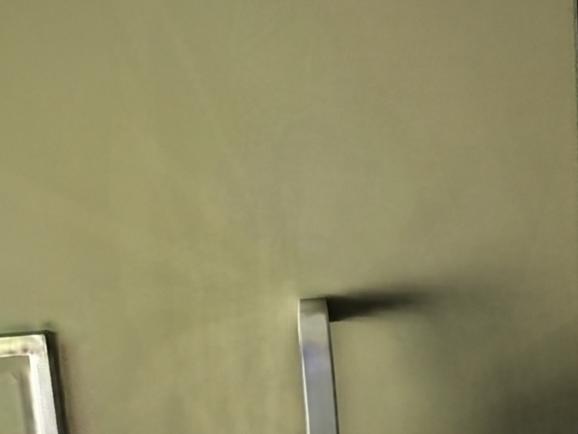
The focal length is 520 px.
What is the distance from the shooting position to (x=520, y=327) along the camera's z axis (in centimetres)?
17.6

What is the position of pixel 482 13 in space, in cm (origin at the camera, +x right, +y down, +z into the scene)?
(6.3, -6.5, 16.9)

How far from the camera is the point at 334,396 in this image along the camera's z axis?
0.148 meters

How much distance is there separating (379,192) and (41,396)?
134mm

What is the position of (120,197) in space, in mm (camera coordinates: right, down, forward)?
(-56, -6, 175)

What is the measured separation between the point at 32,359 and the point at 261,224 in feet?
0.298

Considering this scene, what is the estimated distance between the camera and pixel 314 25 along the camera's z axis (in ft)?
0.558

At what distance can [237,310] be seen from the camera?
0.582ft

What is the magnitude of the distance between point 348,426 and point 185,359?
0.061m

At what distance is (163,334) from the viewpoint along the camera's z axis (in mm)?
179

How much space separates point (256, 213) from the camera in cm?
17.5

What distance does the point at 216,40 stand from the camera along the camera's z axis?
6.74 inches

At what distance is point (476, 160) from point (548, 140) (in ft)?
0.080

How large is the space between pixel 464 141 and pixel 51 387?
162mm

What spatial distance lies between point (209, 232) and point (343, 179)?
0.048m

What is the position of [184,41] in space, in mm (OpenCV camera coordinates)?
(-34, -57, 171)

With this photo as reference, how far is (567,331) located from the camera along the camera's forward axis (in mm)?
176

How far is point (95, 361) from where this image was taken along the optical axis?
18.0cm
